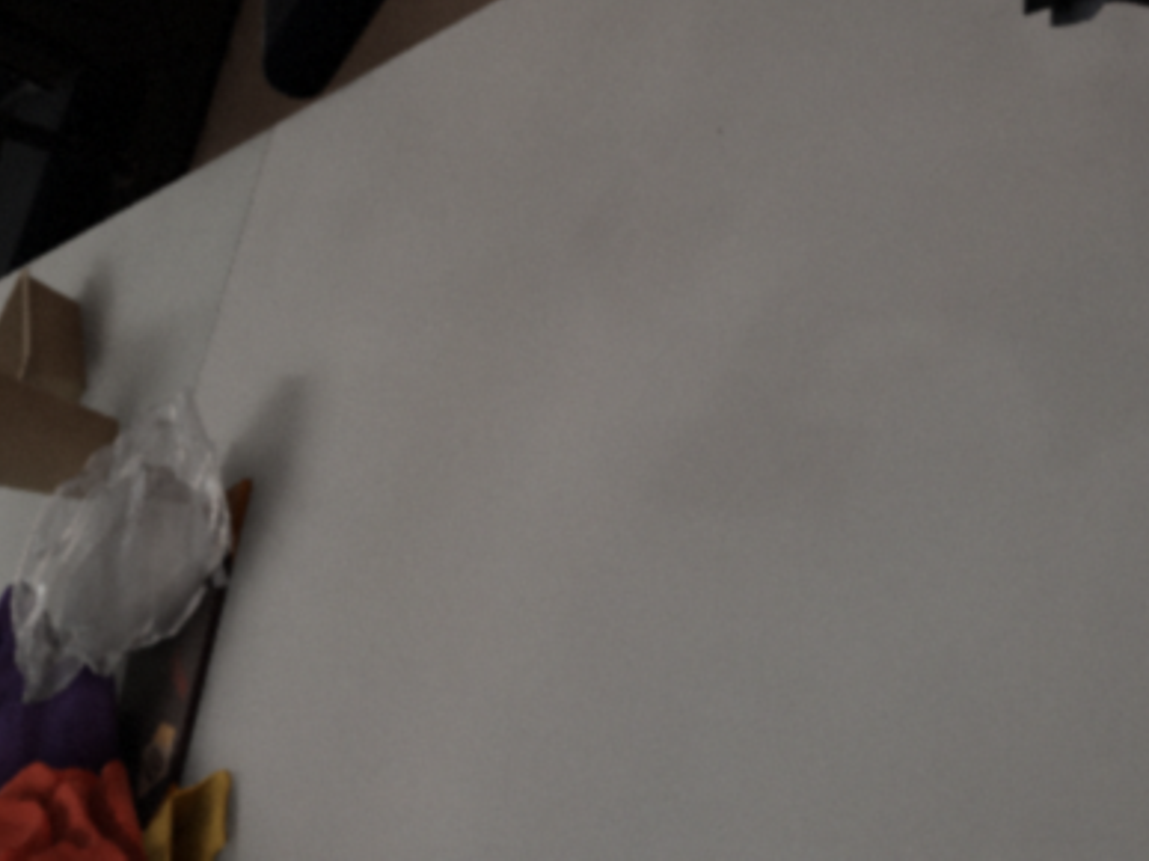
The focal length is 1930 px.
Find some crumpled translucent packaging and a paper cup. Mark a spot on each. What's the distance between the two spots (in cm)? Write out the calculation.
Crumpled translucent packaging: at (78, 562), depth ≈ 86.8 cm
Paper cup: at (48, 443), depth ≈ 113.6 cm
Gap in the image plane ≈ 11.1 cm
Depth gap = 113.6 - 86.8 = 26.8 cm
Distance = √(gap in the image plane² + depth gap²) = √(11.1² + 26.8²) = 29.0 cm
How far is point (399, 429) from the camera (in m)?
0.815
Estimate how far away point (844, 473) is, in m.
0.541
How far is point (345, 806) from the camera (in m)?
0.731
